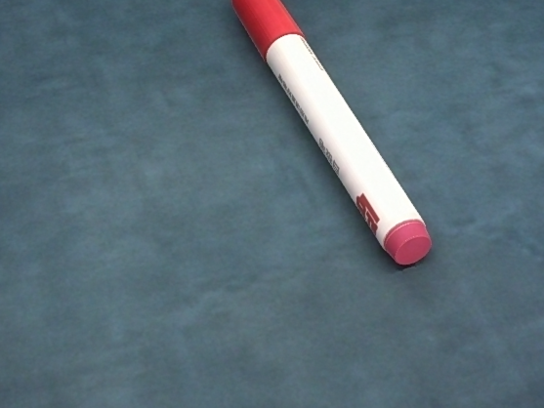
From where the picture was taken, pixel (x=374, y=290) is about 0.50 meters away.
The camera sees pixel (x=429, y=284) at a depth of 0.50 meters.
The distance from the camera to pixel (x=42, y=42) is 0.58 meters.
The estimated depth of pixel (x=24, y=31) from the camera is 0.59 meters.
